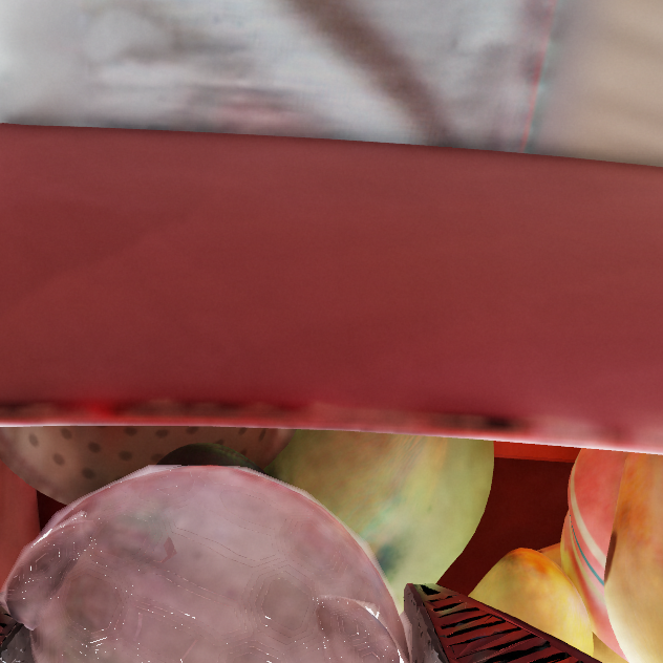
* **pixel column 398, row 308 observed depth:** 0.179 meters
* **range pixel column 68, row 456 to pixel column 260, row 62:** 0.115 meters
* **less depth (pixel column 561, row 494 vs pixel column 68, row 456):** pixel column 68, row 456
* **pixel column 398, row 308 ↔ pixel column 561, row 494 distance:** 0.162 meters
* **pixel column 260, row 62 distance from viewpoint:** 0.246 meters
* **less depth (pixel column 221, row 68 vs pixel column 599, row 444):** pixel column 599, row 444
